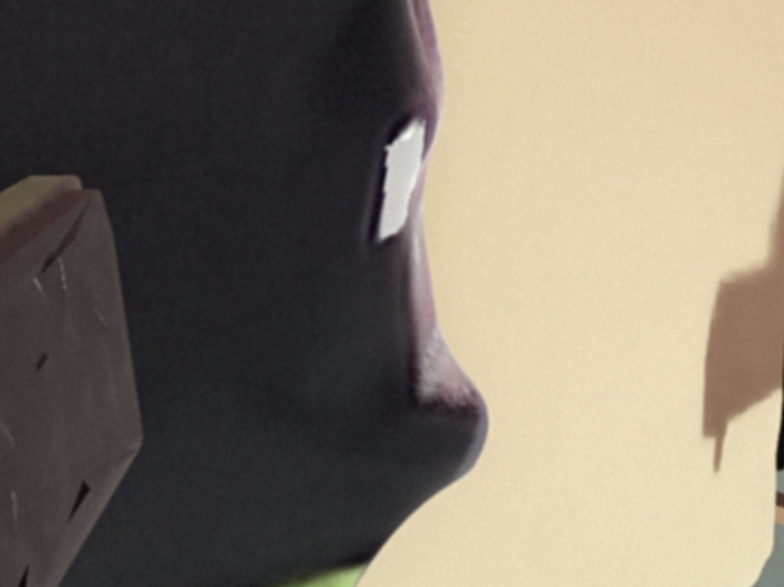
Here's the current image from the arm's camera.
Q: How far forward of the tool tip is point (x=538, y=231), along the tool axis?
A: Approximately 28.4 cm.
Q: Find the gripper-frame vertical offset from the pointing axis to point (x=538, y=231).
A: Down: 9.2 cm.
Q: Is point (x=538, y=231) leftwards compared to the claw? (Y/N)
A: N.
